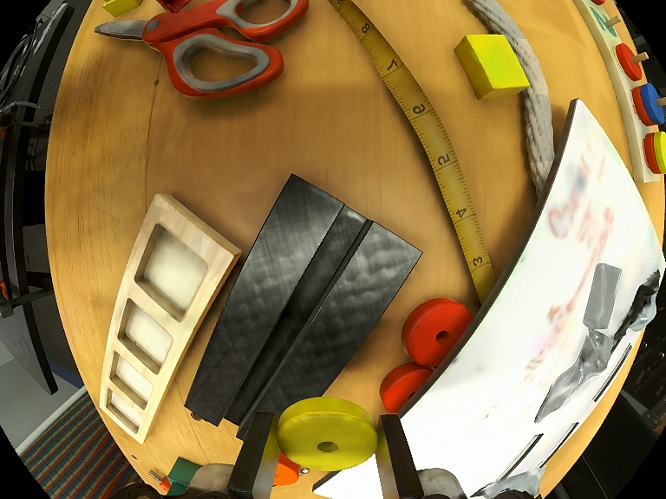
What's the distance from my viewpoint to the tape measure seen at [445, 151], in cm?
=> 10.0
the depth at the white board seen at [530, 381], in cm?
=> 10.4
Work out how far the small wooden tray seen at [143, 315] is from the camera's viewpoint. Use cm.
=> 12.4
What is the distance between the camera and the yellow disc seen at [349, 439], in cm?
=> 7.1
